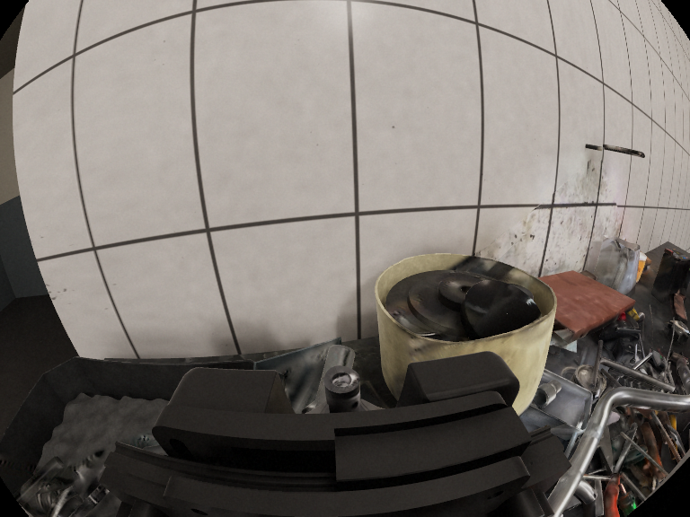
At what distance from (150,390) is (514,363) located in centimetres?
42.8

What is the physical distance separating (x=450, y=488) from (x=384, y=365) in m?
0.30

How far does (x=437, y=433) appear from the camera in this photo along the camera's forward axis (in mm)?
34

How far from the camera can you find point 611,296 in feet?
1.20

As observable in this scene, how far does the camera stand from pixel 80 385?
0.845 feet

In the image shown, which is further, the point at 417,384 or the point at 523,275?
the point at 523,275

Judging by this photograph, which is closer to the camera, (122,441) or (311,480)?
(311,480)

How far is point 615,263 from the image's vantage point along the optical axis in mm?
447

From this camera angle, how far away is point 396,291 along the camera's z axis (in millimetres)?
357

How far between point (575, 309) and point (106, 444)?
0.71 meters

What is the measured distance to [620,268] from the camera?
0.43 metres

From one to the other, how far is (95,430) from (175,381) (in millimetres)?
146

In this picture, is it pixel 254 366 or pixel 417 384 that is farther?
pixel 254 366

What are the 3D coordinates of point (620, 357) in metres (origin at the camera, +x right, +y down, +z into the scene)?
(0.474, 0.171, 0.296)

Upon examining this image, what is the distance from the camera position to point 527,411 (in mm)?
267

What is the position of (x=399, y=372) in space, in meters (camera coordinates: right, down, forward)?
(0.056, 0.117, 0.270)

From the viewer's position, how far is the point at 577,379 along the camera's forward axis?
0.917 feet
